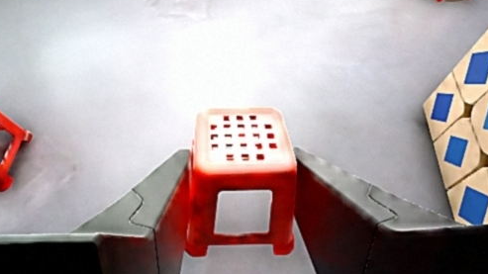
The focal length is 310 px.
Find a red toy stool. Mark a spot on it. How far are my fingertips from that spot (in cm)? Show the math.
Where the fingertips would meet: pixel (231, 162), depth: about 11.1 cm
Red toy stool: pixel (279, 177), depth: about 8.5 cm
Forward = object depth - fingertip depth = 8.5 - 11.1 = -2.6 cm
Right of the fingertips: about 1.1 cm
Down from the fingertips: about 0.2 cm
Straight-line distance = sqrt(forward^2 + right^2 + down^2) = sqrt((-2.6)^2 + 1.1^2 + 0.2^2) = 2.8 cm
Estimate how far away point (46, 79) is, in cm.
21.1
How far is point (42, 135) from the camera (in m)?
0.185
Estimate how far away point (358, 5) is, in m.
0.256
